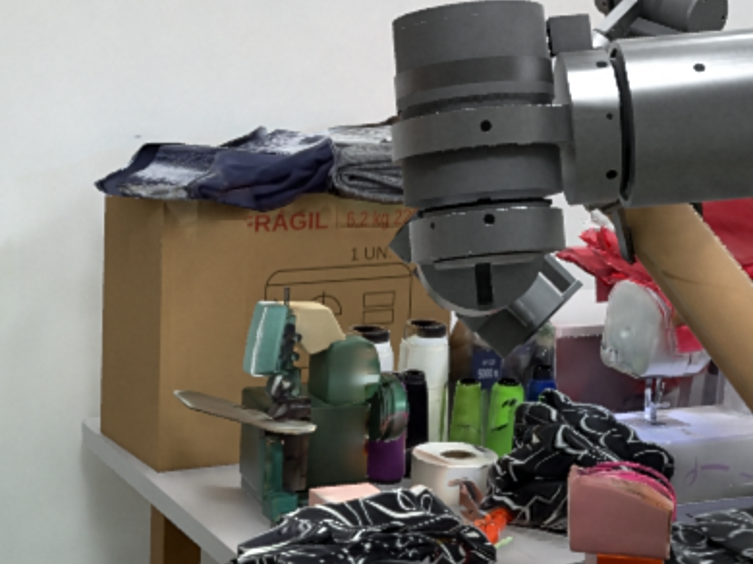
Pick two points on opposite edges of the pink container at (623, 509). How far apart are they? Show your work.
Real size ≈ 10.6 cm
Edge pixels: (567, 509), (675, 509)
Apparent size = 675 - 567 = 108 px
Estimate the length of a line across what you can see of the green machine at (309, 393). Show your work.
Real size ≈ 20.5 cm
Edge pixels: (239, 445), (374, 345)
Apparent size = √((374 - 239)² + (445 - 345)²) = 168 px
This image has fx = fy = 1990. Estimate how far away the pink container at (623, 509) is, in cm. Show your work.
Distance from the camera = focal length × real size / apparent size = 1990 × 10.6 / 108 = 195.3 cm
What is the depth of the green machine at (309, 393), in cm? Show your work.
Distance from the camera = focal length × real size / apparent size = 1990 × 20.5 / 168 = 242.8 cm
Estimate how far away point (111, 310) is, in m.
2.542
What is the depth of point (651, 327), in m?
2.306
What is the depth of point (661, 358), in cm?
231.7
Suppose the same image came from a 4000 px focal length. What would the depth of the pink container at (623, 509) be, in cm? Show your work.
Distance from the camera = focal length × real size / apparent size = 4000 × 10.6 / 108 = 392.6 cm
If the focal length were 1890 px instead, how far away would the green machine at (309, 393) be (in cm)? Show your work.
Distance from the camera = focal length × real size / apparent size = 1890 × 20.5 / 168 = 230.6 cm
